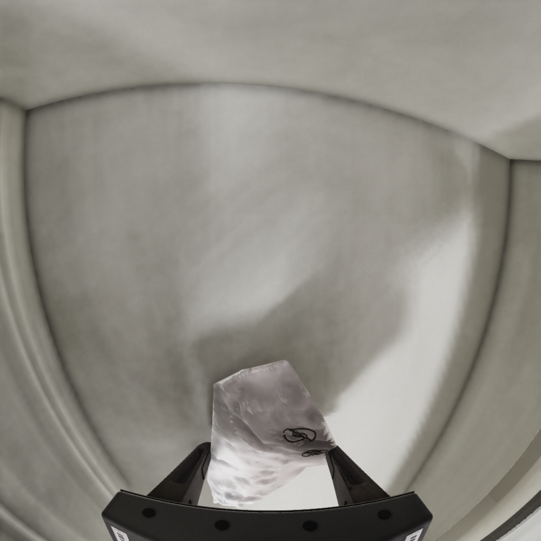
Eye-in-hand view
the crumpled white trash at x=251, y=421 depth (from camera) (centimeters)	11.6
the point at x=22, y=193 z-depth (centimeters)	9.2
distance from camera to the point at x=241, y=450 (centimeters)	13.2
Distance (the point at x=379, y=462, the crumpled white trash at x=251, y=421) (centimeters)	25.5
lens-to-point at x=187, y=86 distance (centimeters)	10.5
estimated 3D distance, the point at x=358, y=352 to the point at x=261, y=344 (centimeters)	7.4
